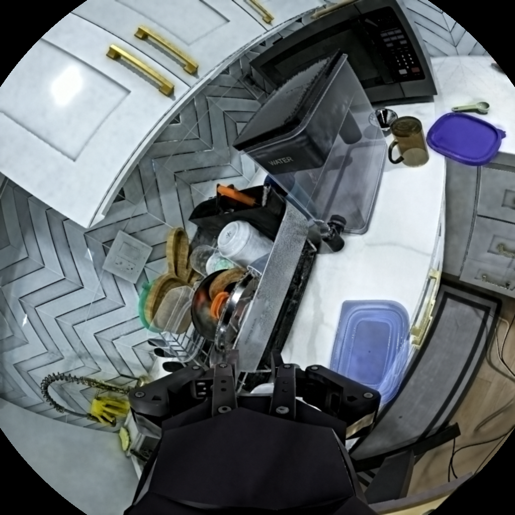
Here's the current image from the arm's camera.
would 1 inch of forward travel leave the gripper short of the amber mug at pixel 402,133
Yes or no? Yes
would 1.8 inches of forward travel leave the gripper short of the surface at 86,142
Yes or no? No
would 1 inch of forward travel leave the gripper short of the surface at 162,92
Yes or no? Yes
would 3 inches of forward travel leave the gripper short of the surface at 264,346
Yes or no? Yes
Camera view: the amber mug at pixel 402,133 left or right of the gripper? Going by the photo, right.
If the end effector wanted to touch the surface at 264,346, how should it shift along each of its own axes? Move the gripper 1.3 centimetres to the right, 4.0 centimetres down and 14.7 centimetres forward.
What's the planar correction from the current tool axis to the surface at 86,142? To center the surface at 86,142 on the tool axis, the gripper moves 25.8 centimetres to the left and 26.9 centimetres up.
